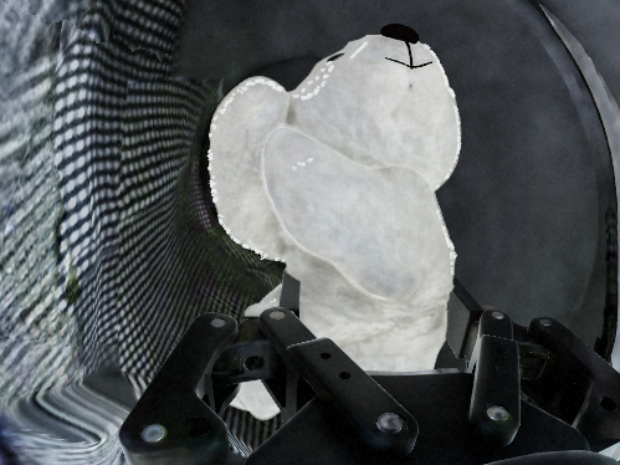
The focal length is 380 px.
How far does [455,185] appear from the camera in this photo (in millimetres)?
382

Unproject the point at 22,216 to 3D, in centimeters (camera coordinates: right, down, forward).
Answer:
(-9.1, -0.6, 9.7)

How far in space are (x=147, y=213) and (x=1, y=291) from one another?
0.112 m

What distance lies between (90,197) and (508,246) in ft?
0.787

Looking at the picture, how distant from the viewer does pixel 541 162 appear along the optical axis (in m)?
0.199

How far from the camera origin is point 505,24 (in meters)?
0.165

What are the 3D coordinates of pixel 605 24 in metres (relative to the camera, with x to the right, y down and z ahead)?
(0.112, -0.080, 0.099)

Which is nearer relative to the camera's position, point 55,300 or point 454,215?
point 55,300

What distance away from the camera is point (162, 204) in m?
0.218

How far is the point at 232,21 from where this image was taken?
9.84 inches

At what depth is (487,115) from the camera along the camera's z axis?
0.804 ft

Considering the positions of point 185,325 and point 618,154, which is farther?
point 185,325

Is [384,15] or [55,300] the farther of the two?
[384,15]

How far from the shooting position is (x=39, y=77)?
9.1 centimetres

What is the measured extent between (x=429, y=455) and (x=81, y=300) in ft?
0.469

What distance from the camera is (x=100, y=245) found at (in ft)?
0.521

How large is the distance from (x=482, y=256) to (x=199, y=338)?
0.228 metres
